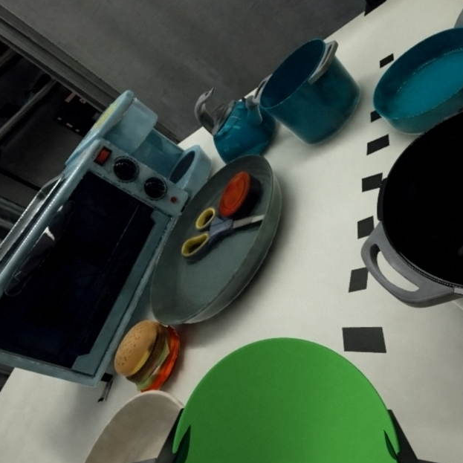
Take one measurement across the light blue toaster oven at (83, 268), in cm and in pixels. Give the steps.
True size: about 41.2 cm
Edge pixels: (36, 372), (154, 113)
Apparent size = sqrt((154 - 36)^2 + (372 - 113)^2) = 285 px
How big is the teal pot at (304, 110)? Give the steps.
True size: about 10.5 cm
Edge pixels: (281, 124), (342, 63)
Apparent size = sqrt((342 - 281)^2 + (124 - 63)^2) = 86 px
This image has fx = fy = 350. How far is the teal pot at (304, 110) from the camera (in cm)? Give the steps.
Distance = focal length * true size / apparent size = 350 * 10.5 / 86 = 42.7 cm
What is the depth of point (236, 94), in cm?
122.6
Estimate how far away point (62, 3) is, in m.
1.081
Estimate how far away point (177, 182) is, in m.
0.677
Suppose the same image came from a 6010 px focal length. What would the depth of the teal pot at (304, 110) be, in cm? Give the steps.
Distance = focal length * true size / apparent size = 6010 * 10.5 / 86 = 733.8 cm
